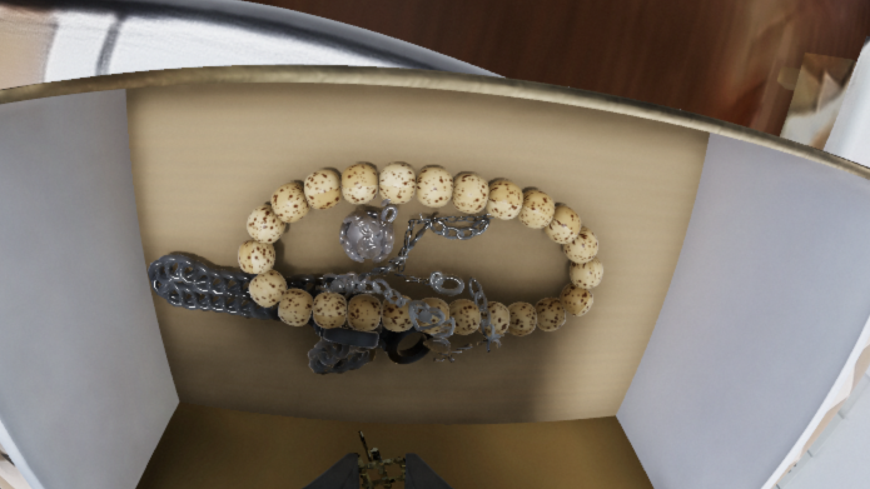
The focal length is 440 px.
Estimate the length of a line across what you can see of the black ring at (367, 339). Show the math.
True span ≈ 1.6 cm
Opposite edges: (320, 330), (377, 341)
Span in pixels = sqrt((377 - 320)^2 + (341 - 330)^2) = 58 px
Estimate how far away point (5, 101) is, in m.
0.034
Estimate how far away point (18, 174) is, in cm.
6.4
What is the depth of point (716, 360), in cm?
9.7
